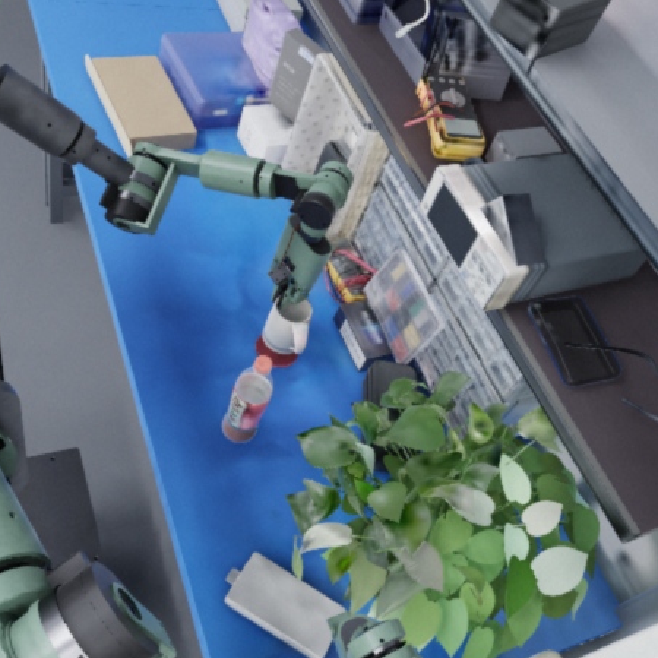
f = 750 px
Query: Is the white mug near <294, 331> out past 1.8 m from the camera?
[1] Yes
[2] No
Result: 2
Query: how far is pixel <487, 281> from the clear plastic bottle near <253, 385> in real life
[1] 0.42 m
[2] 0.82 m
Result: 1
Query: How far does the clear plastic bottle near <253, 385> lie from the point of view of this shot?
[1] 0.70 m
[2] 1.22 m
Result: 2
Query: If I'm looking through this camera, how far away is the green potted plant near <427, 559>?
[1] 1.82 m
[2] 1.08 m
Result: 2
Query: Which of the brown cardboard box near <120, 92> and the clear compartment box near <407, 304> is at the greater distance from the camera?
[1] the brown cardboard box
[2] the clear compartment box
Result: 1
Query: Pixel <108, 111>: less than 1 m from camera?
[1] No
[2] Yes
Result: 1
